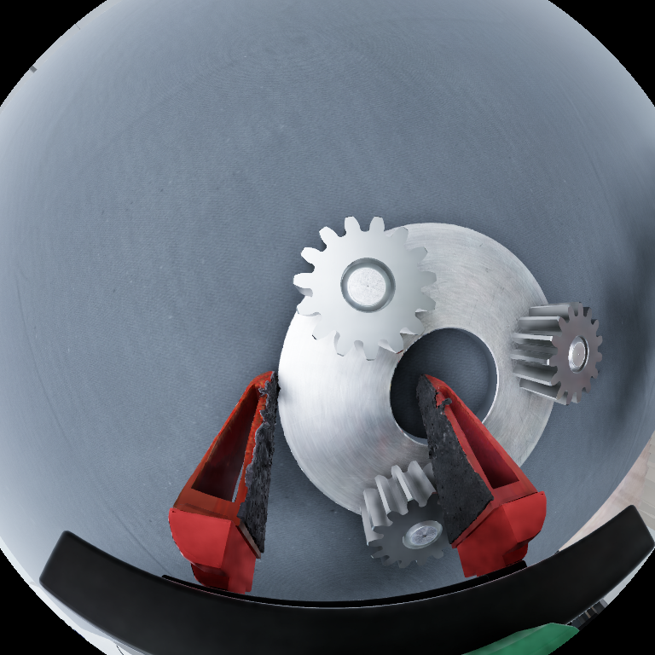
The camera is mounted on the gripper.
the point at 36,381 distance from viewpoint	11 centimeters.
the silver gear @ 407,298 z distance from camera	7 centimeters.
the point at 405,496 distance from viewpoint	8 centimeters.
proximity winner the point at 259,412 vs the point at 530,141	The point at 259,412.
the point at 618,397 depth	11 centimeters.
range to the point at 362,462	10 centimeters.
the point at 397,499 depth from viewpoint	9 centimeters.
